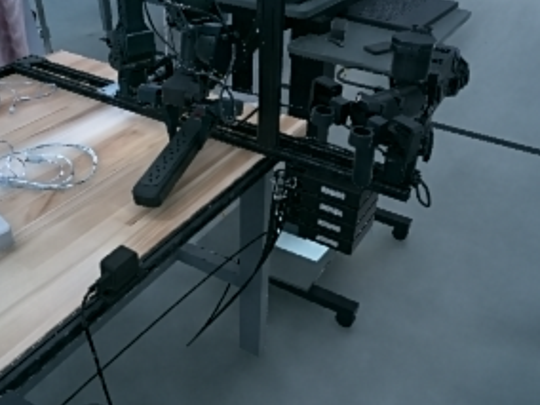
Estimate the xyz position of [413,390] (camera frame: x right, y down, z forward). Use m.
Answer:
(0.413, 0.541, 1.516)

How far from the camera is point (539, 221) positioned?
2.218 m

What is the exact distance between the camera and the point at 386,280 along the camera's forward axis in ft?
6.205

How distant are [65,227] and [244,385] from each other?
0.851 meters

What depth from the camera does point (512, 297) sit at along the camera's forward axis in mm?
1842

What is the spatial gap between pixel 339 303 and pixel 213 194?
0.847m

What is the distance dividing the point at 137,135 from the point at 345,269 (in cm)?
105.4

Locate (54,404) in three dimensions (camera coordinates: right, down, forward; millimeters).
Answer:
(-584, 547, 1445)

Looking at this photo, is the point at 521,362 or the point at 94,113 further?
the point at 521,362

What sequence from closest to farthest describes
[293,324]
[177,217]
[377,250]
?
[177,217] → [293,324] → [377,250]

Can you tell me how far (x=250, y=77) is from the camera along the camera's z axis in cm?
288.6

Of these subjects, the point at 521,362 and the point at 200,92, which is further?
the point at 521,362

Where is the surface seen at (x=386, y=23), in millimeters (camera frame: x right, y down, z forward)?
(302, -461, 1392)

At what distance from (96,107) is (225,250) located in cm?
76.2

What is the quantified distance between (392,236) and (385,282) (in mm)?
272

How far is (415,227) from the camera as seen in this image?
2155 mm

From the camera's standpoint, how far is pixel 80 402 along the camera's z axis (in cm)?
145.2

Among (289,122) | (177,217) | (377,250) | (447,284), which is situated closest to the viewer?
(177,217)

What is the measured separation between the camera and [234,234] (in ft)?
6.248

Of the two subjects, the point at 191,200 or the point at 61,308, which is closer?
the point at 61,308

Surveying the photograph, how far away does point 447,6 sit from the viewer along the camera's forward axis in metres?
1.539

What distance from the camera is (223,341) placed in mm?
1641

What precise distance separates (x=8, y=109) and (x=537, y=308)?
1.701 metres
